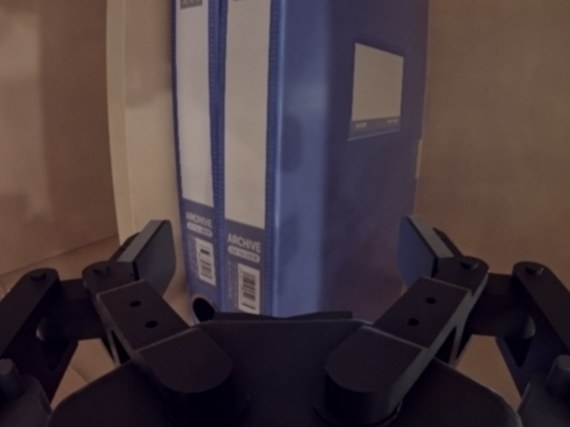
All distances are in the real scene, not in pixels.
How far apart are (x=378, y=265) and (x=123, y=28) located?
0.837 feet

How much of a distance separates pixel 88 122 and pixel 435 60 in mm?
502

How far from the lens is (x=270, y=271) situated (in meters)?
0.20

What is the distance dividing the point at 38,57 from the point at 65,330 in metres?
0.53

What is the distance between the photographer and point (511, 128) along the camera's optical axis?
0.40 m

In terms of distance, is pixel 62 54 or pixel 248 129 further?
pixel 62 54

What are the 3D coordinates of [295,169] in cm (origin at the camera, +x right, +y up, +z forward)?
(0.5, 2.1, 19.1)

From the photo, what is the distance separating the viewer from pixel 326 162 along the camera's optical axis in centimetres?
21.5

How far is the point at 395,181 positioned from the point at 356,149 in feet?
0.29

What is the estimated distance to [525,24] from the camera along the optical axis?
35.2 centimetres

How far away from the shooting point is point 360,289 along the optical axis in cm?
30.1

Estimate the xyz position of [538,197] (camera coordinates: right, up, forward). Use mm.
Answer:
(288, 15, 398)

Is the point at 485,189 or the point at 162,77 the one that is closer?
the point at 162,77

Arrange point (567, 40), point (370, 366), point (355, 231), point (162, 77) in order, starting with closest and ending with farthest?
point (370, 366), point (162, 77), point (355, 231), point (567, 40)

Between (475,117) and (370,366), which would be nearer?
(370,366)

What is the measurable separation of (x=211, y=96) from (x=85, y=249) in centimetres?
50.4

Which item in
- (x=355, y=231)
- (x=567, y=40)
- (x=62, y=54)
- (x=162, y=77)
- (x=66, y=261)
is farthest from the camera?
(x=66, y=261)

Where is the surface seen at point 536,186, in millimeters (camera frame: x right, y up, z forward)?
(285, 26, 396)

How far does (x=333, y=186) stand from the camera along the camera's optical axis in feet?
0.75

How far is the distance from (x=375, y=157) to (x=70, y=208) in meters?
0.50

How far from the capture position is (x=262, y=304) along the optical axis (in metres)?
0.20

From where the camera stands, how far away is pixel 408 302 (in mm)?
79

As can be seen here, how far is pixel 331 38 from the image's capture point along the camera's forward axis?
0.19m
